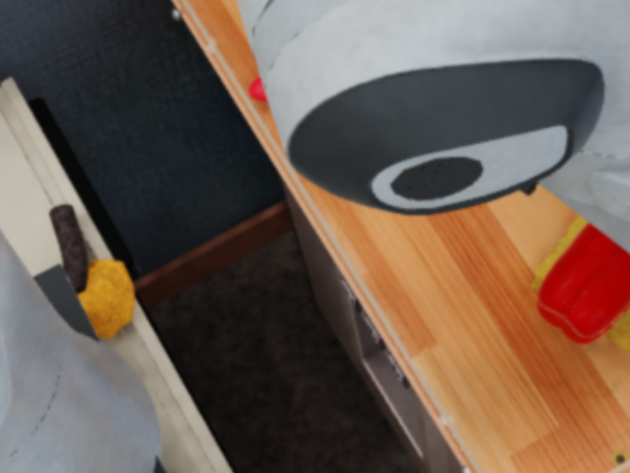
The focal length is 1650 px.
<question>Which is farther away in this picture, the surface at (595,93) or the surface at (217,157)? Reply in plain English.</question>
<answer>Between the surface at (217,157) and the surface at (595,93), the one that lies farther from the camera is the surface at (217,157).</answer>
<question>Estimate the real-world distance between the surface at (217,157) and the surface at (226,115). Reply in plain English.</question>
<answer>The segment joining the surface at (217,157) and the surface at (226,115) has a length of 0.2 feet.</answer>
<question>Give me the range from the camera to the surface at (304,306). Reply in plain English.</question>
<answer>Along the camera's viewing axis, the surface at (304,306) is 4.6 feet out.</answer>
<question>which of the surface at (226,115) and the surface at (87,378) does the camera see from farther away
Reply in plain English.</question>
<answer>In terms of distance to the camera, between the surface at (226,115) and the surface at (87,378) the larger belongs to the surface at (226,115).</answer>
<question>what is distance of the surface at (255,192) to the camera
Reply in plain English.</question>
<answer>The estimated depth of the surface at (255,192) from the camera is 4.4 feet.</answer>
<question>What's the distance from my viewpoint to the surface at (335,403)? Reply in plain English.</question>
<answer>The depth of the surface at (335,403) is 4.5 feet.</answer>
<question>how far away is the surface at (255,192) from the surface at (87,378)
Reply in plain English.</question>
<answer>The real-world distance between the surface at (87,378) and the surface at (255,192) is approximately 2.0 feet.</answer>
